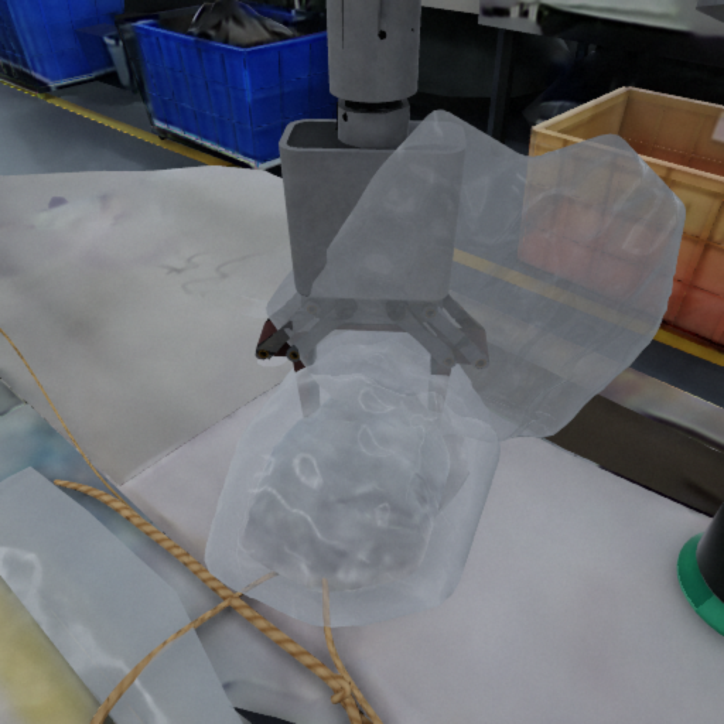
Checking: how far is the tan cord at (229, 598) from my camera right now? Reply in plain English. Estimated at 321 mm.
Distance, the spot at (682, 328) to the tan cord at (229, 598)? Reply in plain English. 1770 mm or so.
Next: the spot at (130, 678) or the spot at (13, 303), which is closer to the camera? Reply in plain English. I'd say the spot at (130, 678).
